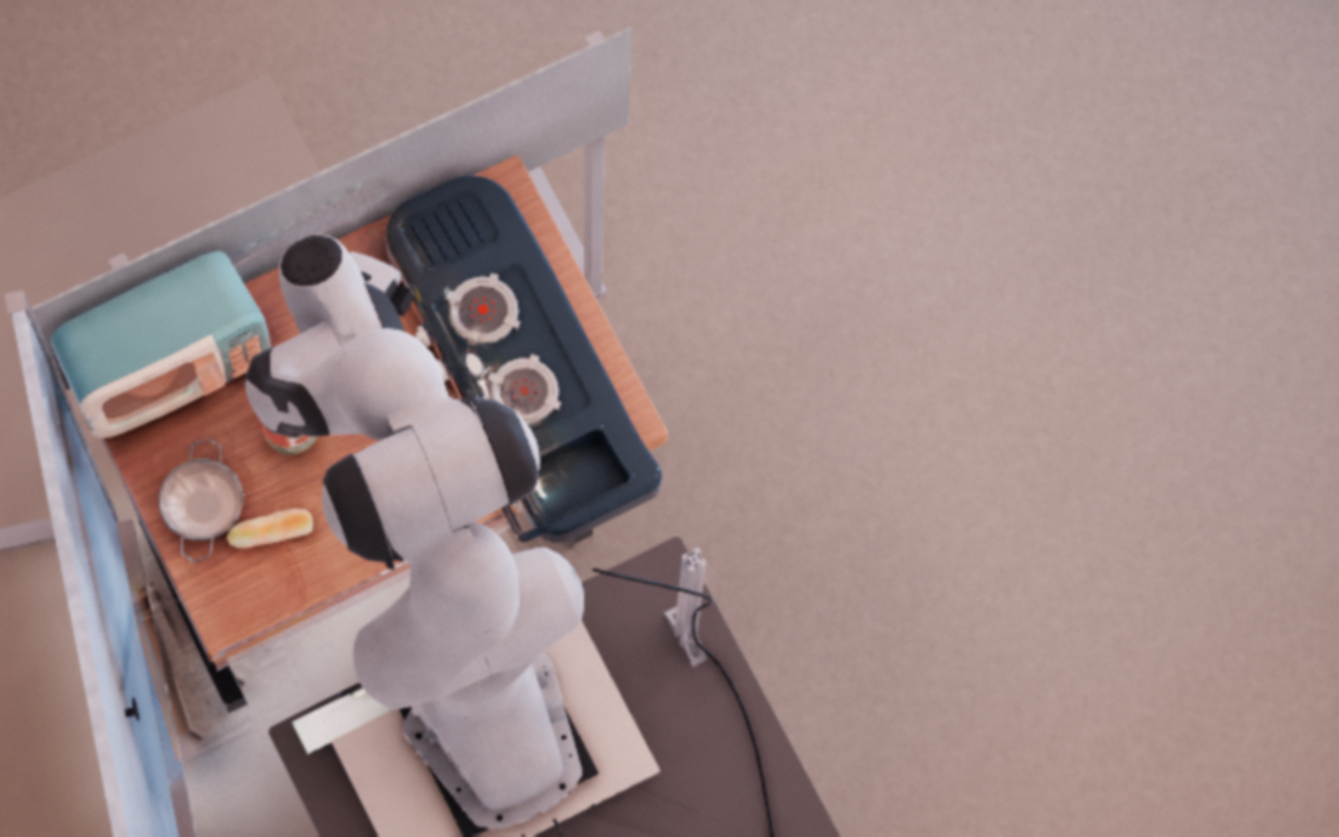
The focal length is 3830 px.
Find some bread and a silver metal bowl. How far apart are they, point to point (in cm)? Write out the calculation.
Bread: pixel (274, 527), depth ≈ 443.9 cm
Silver metal bowl: pixel (189, 503), depth ≈ 447.2 cm
Gap in the image plane ≈ 10.7 cm
Depth gap = 447.2 − 443.9 = 3.3 cm
Straight-line distance = √(gap in the image plane² + depth gap²) = √(10.7² + 3.3²) = 11.2 cm
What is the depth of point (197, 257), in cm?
440.6
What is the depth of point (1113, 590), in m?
5.211
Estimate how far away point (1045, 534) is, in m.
5.232
